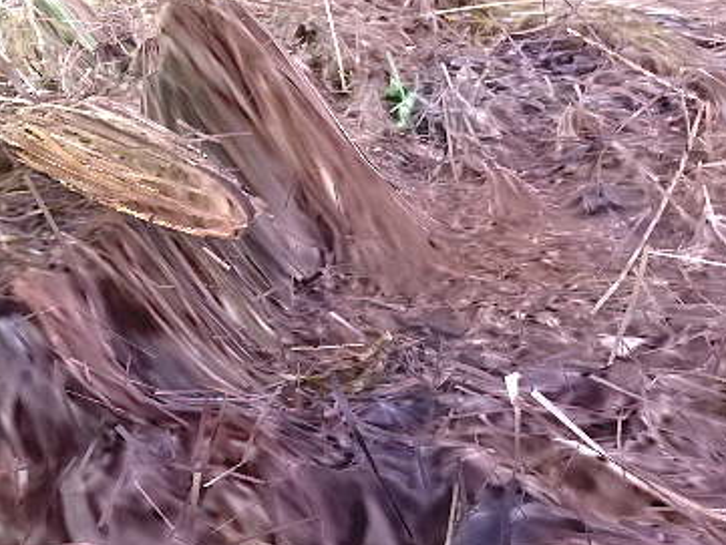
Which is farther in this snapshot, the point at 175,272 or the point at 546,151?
the point at 546,151

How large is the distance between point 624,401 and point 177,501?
0.203 m

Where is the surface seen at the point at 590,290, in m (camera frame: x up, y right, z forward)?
(-0.010, 0.127, 0.498)

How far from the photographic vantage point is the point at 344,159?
50.9 centimetres

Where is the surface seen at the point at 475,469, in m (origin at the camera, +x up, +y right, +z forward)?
(-0.080, 0.046, 0.359)

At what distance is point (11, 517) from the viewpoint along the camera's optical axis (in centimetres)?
31.0

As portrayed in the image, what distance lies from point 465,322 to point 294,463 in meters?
0.154

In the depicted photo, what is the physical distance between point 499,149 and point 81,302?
16.03 inches

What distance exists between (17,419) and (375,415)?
156 mm

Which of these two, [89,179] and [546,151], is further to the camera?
[546,151]

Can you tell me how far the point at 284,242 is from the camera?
52.7 cm

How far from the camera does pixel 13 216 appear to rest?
394mm

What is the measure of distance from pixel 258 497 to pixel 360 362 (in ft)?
0.383

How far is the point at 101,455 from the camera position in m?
0.326

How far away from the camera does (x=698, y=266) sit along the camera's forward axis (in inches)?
19.97

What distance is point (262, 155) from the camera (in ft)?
1.649

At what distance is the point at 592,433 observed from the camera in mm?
391

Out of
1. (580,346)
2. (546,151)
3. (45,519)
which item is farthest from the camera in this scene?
(546,151)

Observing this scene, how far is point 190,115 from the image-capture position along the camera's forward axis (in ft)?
1.562

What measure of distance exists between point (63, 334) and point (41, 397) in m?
0.027

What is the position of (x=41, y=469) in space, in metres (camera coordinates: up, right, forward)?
(-0.072, -0.118, 0.322)

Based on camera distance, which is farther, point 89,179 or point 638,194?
point 638,194

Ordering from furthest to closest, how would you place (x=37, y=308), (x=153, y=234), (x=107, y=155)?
(x=153, y=234) > (x=107, y=155) > (x=37, y=308)
